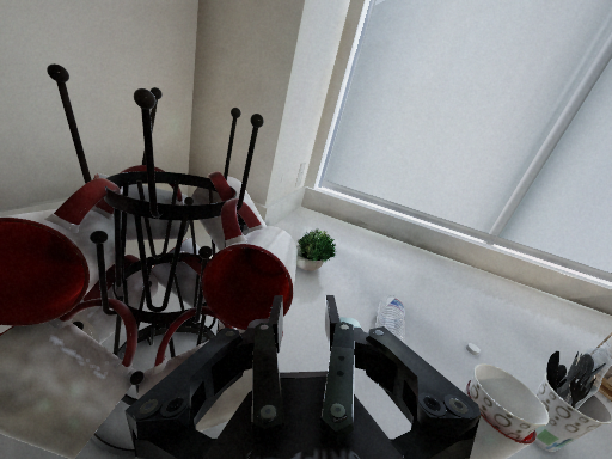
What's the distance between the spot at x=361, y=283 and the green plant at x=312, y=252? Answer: approx 196 mm
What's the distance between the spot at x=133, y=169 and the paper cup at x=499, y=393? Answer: approx 625 mm
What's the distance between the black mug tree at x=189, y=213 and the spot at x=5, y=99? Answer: approx 543 mm
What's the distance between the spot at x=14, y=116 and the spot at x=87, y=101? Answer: approx 139 mm
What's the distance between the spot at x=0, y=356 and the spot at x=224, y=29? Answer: approx 899 mm
